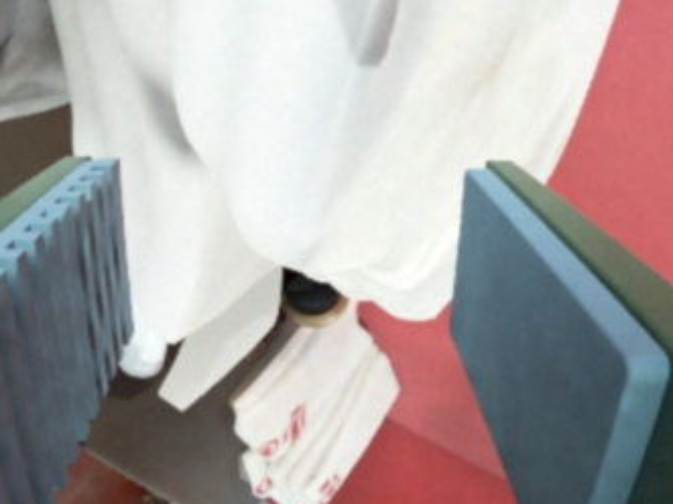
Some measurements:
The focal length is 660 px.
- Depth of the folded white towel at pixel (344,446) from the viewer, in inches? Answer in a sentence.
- From the viewpoint of this photo, the folded white towel at pixel (344,446) is 51.6 in away.
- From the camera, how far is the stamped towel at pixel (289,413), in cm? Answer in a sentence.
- The estimated depth of the stamped towel at pixel (289,413) from the camera is 111.7 cm.
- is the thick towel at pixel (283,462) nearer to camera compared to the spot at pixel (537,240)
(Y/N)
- N
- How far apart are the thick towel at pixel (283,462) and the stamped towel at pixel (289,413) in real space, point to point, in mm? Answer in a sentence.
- The distance separating the thick towel at pixel (283,462) and the stamped towel at pixel (289,413) is roughly 176 mm.
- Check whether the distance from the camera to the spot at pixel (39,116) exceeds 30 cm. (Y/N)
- Y
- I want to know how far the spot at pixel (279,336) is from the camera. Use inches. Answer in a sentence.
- Looking through the camera, the spot at pixel (279,336) is about 42.0 in away.
